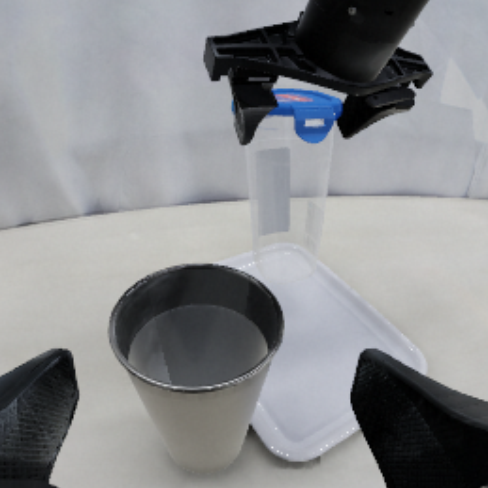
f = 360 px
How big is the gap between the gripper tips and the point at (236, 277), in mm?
~100 mm
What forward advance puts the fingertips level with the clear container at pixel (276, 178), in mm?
~185 mm
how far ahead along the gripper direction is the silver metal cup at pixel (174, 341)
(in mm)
~84 mm
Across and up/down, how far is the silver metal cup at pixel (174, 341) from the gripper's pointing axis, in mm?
21 mm to the left / 30 mm down
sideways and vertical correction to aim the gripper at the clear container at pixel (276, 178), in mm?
54 mm to the right / 61 mm up
